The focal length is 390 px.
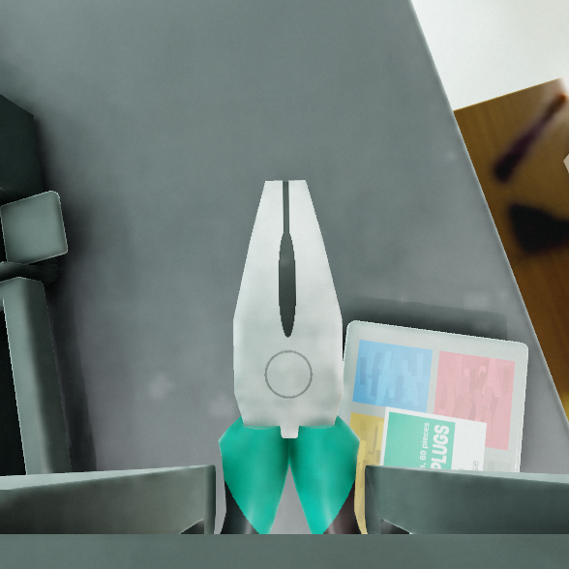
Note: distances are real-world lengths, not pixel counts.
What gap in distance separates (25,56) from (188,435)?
237 mm

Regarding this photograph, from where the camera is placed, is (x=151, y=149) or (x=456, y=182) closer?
(x=456, y=182)

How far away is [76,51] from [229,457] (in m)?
0.247

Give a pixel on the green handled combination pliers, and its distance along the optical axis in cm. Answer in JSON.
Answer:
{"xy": [284, 404], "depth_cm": 8.4}

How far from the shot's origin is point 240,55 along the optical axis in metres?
0.212

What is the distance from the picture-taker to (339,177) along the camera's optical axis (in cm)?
19.6

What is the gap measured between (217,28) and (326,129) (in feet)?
0.283

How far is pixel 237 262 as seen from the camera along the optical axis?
19.6 cm

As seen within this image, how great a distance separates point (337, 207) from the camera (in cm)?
19.4

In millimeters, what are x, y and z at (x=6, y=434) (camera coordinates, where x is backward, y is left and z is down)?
(-184, 135, 73)

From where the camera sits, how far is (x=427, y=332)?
0.162 metres

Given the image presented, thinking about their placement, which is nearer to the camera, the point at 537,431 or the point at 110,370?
the point at 537,431

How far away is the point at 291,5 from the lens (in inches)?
8.37

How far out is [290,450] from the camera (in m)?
0.085

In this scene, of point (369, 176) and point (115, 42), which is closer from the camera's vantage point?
point (369, 176)

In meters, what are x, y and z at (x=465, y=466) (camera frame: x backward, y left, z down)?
(-0.153, -0.071, 0.072)

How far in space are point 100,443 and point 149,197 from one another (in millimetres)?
129

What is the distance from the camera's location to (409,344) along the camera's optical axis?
0.530 ft
